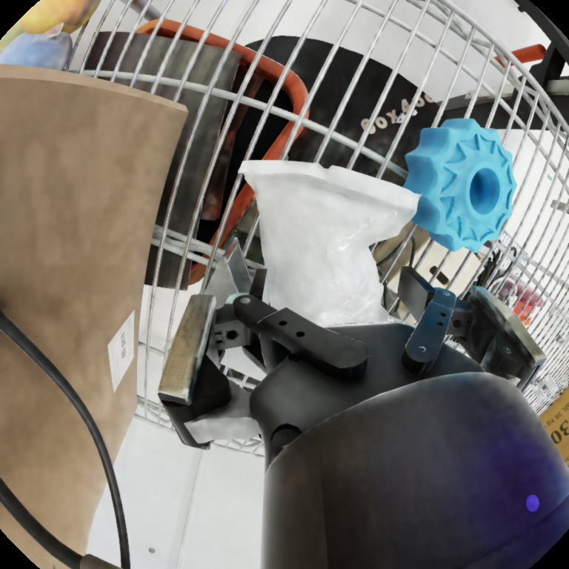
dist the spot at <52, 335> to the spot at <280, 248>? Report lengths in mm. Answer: Roughly 130 mm in a straight line.
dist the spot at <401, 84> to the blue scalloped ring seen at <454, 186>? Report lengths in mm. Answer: Roughly 391 mm in a straight line.
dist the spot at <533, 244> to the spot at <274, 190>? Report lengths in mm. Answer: Roughly 1404 mm in a straight line.
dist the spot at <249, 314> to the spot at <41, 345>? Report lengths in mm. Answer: Roughly 93 mm in a straight line.
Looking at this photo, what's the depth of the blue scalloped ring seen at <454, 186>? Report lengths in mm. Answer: It's about 111 mm away.
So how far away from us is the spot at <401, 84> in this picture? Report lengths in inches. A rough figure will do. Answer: It's 13 in away.
